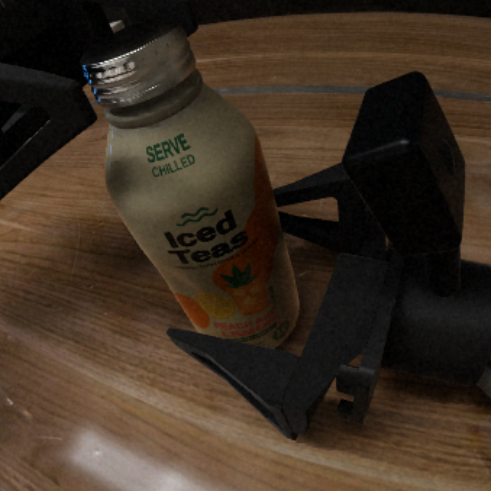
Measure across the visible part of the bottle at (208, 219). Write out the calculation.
Real size ≈ 5.9 cm
Endpoints: (141, 249), (272, 191)
Size in pixels = √((272 - 141)² + (249 - 191)²) = 143 px
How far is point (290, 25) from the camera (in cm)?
57.0
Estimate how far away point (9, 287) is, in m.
0.34
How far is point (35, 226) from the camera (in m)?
0.40
